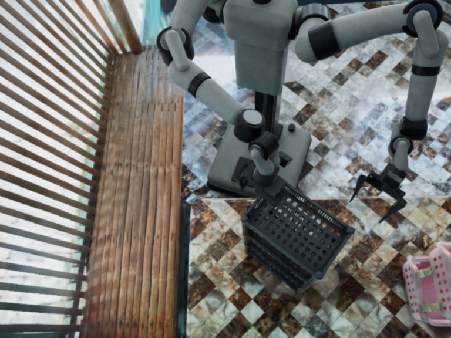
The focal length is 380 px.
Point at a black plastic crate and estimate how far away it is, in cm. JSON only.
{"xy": [349, 232], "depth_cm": 99.1}
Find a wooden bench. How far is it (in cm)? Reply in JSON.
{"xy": [146, 262], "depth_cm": 152.2}
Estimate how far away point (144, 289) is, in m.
1.481
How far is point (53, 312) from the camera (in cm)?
133.3
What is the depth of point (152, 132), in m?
1.750
